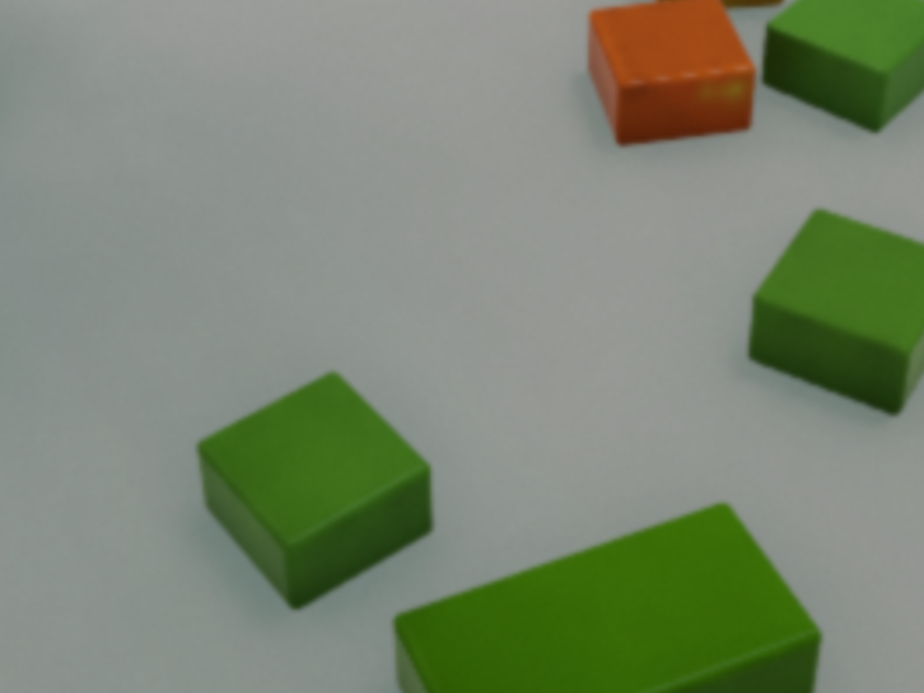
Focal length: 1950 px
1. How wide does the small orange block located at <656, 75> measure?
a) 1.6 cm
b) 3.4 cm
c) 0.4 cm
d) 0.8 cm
b
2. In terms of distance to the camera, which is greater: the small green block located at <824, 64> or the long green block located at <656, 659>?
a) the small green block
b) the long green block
a
